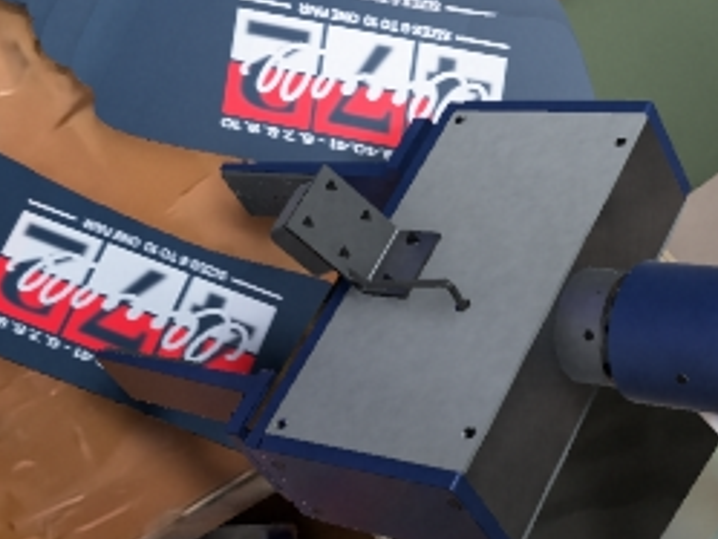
**Question:** Which of pixel x=526, y=249 and pixel x=347, y=177 is the camera farther from?
**Answer:** Pixel x=347, y=177.

**Question:** Along the viewing direction, how far away is pixel x=21, y=384, in centimeters?
**Answer:** About 58.1 cm.

**Question:** Camera distance of pixel x=335, y=255, in centimeters?
**Answer:** About 48.3 cm.

